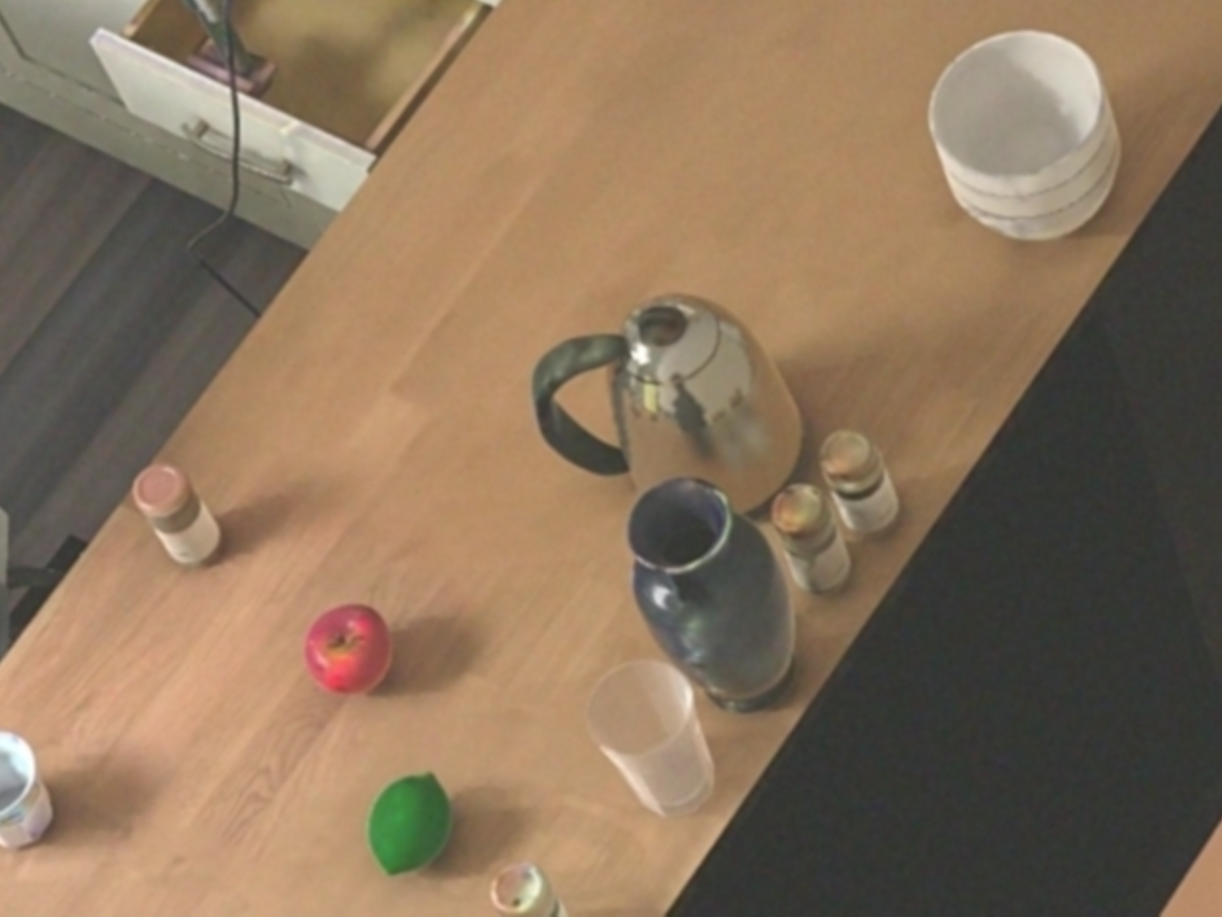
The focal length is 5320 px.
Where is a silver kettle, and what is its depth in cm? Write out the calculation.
Position in the image: (745, 442)
Opposite edges: (567, 462), (786, 386)
Apparent span = √((786 − 567)² + (462 − 386)²) = 232 px
True span ≈ 19.6 cm
Distance = focal length × true span ÷ apparent span = 5320 × 19.6 ÷ 232 = 449.4 cm
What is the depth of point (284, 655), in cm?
457.6
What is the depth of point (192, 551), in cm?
461.5
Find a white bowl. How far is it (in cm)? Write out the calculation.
Position in the image: (1052, 125)
Opposite edges: (934, 141), (1102, 85)
Apparent span = √((1102 − 934)² + (141 − 85)²) = 177 px
True span ≈ 15.2 cm
Distance = focal length × true span ÷ apparent span = 5320 × 15.2 ÷ 177 = 456.9 cm
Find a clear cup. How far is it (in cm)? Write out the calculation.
Position in the image: (647, 699)
Opposite edges: (617, 766), (694, 708)
Apparent span = √((694 − 617)² + (766 − 708)²) = 96 px
True span ≈ 8.1 cm
Distance = focal length × true span ÷ apparent span = 5320 × 8.1 ÷ 96 = 448.9 cm
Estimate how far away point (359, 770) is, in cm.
449.9
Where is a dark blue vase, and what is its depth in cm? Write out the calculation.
Position in the image: (741, 586)
Opposite edges: (646, 629), (780, 562)
Apparent span = √((780 − 646)² + (629 − 562)²) = 150 px
True span ≈ 12.1 cm
Distance = focal length × true span ÷ apparent span = 5320 × 12.1 ÷ 150 = 429.1 cm
